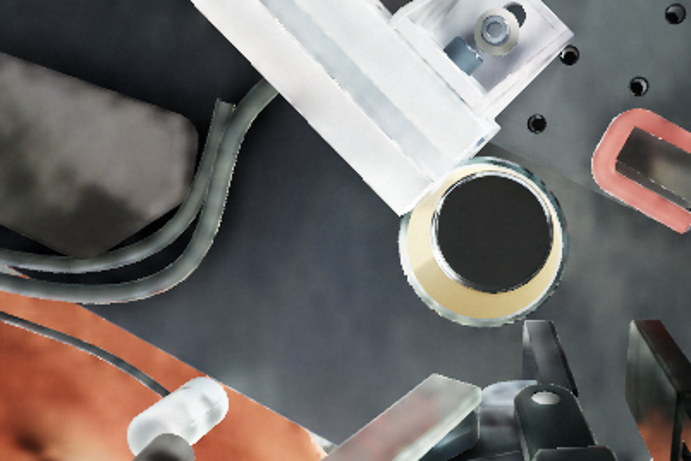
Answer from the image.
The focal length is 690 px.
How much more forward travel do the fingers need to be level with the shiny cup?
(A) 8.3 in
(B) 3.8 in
(B)
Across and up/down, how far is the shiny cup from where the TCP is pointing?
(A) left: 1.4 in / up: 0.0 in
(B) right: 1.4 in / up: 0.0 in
(A)
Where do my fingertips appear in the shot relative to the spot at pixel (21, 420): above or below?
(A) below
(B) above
(B)
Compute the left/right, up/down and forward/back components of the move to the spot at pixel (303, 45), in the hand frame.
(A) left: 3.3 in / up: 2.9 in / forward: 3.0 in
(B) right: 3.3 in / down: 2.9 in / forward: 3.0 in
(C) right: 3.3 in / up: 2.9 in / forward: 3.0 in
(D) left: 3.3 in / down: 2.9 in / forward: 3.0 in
(A)
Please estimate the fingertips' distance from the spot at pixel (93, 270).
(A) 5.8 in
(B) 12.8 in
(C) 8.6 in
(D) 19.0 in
(C)
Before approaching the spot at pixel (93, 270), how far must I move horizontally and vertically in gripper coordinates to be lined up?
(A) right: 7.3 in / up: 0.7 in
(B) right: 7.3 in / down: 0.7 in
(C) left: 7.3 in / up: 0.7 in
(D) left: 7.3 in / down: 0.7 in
(D)
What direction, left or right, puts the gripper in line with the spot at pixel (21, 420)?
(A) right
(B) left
(B)
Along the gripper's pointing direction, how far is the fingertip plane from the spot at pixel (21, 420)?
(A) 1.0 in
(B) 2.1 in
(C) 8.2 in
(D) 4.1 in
(C)
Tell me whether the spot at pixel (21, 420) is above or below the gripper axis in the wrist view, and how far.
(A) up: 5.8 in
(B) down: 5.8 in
(B)
